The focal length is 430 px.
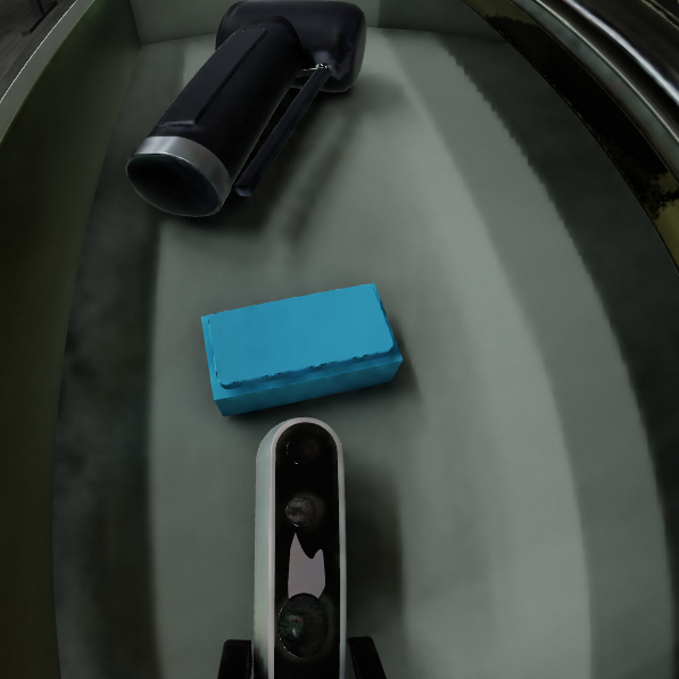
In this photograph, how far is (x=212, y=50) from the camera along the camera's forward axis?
0.272 m

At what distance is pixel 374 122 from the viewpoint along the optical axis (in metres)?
0.235

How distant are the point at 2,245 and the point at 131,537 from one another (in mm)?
111

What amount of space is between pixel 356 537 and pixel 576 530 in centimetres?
8.9

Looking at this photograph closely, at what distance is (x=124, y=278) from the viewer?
172mm

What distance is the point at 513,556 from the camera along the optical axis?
0.446ft

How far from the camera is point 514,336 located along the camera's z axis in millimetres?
177

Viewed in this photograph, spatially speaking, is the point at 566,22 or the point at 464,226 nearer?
the point at 566,22

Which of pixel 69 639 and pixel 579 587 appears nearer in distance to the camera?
pixel 69 639

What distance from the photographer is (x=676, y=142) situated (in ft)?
0.261

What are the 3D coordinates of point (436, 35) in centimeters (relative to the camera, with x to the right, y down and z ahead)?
(9.5, -26.7, 31.2)

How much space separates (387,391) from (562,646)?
125mm

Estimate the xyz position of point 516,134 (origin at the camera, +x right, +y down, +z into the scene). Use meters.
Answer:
(0.120, -0.134, 0.248)

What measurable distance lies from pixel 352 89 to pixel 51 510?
286 mm

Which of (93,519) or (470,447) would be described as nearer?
(93,519)

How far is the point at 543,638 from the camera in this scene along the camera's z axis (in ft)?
0.400

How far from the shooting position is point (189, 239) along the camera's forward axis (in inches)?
7.24

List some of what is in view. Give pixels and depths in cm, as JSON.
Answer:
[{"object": "blue block", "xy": [356, 337], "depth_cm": 14.1}]
